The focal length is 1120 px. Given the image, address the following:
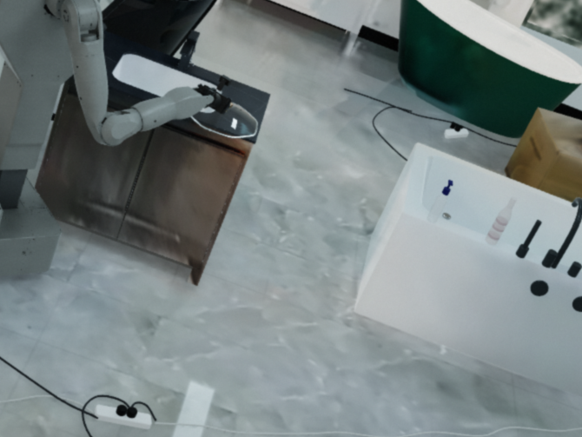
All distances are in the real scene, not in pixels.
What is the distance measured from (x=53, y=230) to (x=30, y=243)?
0.112 metres

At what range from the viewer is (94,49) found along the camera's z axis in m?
3.850

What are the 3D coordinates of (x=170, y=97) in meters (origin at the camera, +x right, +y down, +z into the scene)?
(-0.447, -0.449, 4.148)

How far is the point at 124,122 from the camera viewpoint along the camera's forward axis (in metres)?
3.987

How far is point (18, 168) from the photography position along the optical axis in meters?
4.314

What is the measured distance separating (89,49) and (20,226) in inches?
35.19

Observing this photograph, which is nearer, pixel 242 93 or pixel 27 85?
pixel 27 85

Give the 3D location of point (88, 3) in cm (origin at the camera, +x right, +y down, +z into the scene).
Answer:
(-69.3, -73.3, 380.9)

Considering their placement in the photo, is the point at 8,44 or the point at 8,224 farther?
the point at 8,224

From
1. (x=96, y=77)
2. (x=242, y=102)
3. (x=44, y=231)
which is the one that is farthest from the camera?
(x=242, y=102)

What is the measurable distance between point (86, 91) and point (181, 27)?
133.1cm

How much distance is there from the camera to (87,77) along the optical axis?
3.869m

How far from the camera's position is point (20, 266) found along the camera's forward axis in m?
4.408

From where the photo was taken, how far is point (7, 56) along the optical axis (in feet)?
12.989

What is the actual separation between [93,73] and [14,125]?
479mm

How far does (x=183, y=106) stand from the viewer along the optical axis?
4.159 m

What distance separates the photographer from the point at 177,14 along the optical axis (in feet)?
16.292
